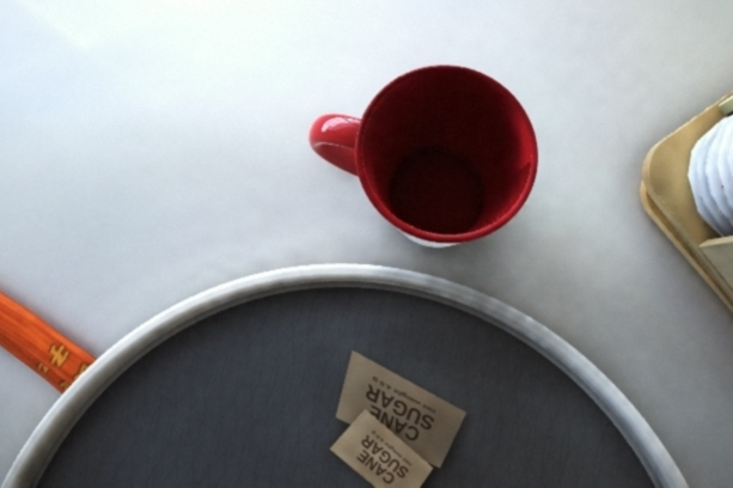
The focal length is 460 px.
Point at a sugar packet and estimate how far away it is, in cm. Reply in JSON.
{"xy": [361, 455], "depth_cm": 28.3}
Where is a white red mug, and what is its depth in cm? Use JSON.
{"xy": [415, 148], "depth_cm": 31.5}
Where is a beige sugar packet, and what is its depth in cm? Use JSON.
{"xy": [437, 428], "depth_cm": 28.4}
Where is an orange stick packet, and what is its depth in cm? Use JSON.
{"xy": [34, 345], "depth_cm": 31.8}
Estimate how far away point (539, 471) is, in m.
0.280
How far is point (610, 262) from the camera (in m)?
0.315
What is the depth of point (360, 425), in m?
0.284
